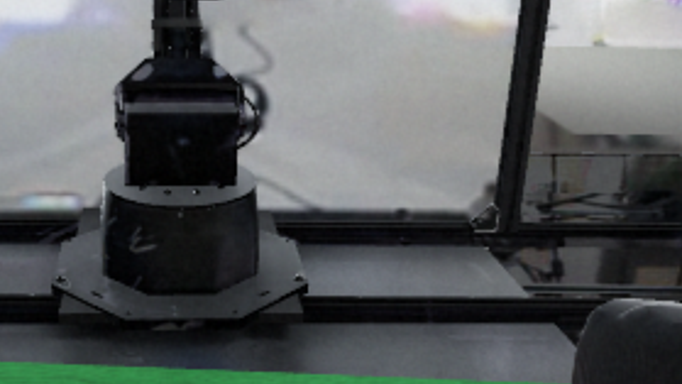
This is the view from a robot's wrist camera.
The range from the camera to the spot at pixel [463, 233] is 89 cm.
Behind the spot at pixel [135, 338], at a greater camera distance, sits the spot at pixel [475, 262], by 20 cm.
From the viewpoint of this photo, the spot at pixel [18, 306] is 67 cm away.
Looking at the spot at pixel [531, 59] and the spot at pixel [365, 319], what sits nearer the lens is the spot at pixel [365, 319].
